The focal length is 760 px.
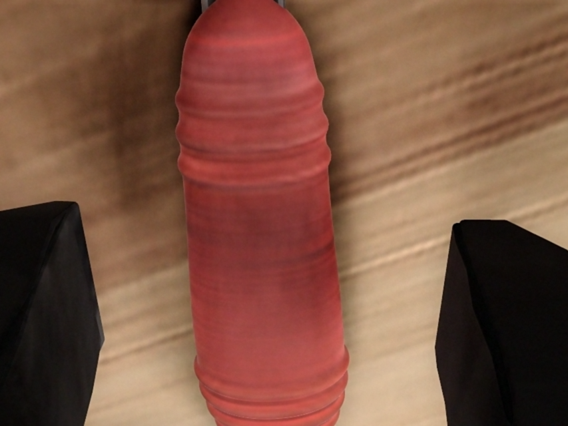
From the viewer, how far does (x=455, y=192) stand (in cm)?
10.8

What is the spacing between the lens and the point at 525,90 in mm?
99

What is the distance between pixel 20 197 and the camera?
0.360 feet

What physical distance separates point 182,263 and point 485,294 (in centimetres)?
5.4

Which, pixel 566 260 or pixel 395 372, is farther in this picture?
pixel 395 372

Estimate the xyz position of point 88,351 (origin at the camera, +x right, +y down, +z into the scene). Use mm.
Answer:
(-23, 17, 91)

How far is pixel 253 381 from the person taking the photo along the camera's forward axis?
106mm

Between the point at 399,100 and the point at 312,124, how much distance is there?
0.67 inches

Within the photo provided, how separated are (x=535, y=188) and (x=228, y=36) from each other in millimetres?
50

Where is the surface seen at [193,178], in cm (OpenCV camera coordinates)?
(-1.1, -0.4, 9.1)

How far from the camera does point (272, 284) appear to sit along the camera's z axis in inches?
3.78

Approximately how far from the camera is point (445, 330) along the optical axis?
3.57 inches

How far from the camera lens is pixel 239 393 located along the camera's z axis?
0.107 metres

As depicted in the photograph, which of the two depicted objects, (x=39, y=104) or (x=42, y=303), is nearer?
(x=42, y=303)

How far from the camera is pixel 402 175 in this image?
0.349 feet

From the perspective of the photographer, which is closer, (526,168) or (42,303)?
(42,303)

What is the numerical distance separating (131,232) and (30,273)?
38 mm

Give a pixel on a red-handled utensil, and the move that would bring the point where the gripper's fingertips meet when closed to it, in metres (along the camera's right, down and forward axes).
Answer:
(281, 323), offset (0.002, 0.006, 0.003)
